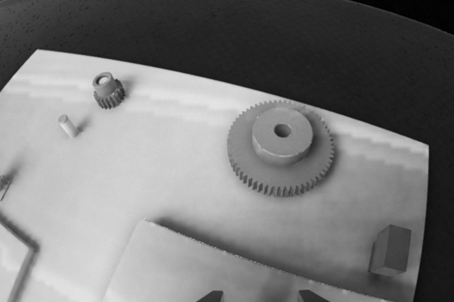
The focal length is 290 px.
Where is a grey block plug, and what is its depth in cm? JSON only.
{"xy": [394, 263], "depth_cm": 11.4}
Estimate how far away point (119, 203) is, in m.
0.156
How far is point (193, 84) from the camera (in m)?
0.200
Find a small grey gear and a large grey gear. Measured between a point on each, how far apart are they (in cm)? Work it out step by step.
Small grey gear: at (112, 94), depth: about 18.4 cm
Large grey gear: at (257, 151), depth: about 15.7 cm
Gap in the image plane: about 11.1 cm
Depth gap = 18.4 - 15.7 = 2.7 cm
Distance = sqrt(gap in the image plane^2 + depth gap^2) = sqrt(11.1^2 + 2.7^2) = 11.4 cm
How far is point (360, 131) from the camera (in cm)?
18.1
